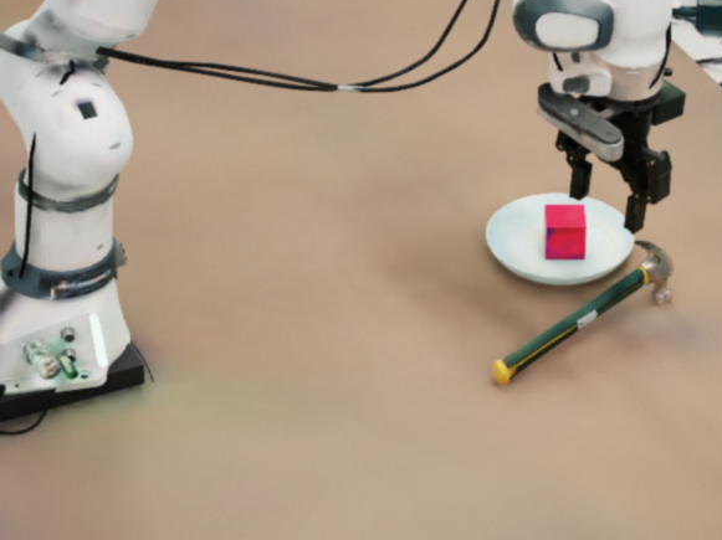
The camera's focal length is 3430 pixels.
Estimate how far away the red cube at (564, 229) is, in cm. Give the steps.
Physical span ≈ 6.7 cm
Edges: (564, 204), (564, 259)
Span in the image = 259 - 204 = 55 px
Distance from the camera = focal length * physical span / span in the image = 3430 * 6.7 / 55 = 417.8 cm
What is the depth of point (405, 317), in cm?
411.3
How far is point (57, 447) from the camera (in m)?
3.892
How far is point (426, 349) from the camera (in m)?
4.061
